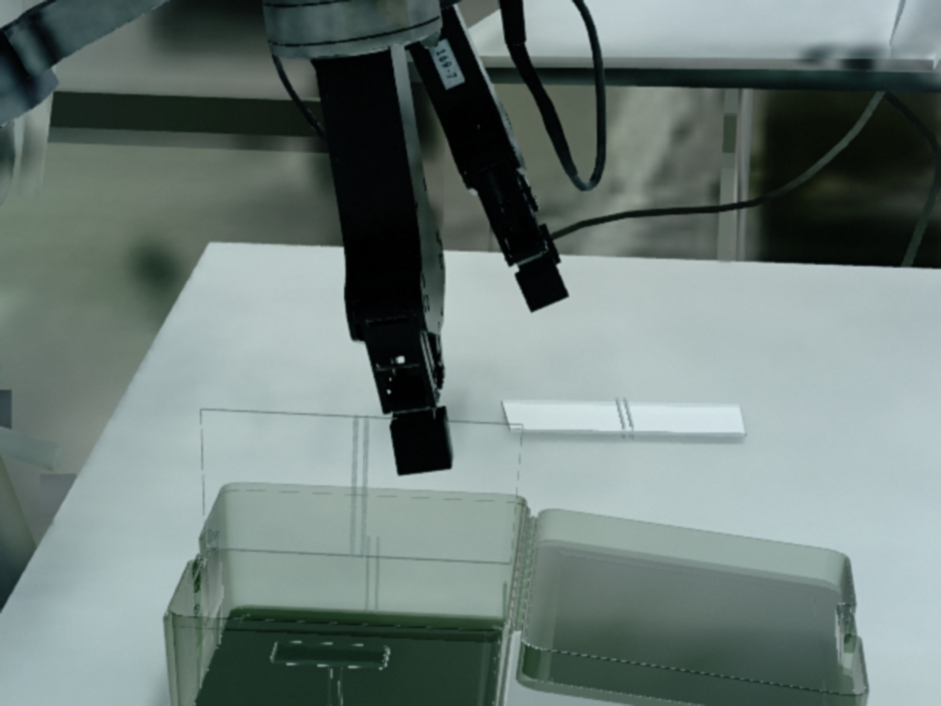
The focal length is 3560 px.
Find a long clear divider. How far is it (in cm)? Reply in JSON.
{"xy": [732, 419], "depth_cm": 157.3}
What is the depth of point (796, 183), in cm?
202.5
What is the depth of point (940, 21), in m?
2.073
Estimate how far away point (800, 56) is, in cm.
193.7
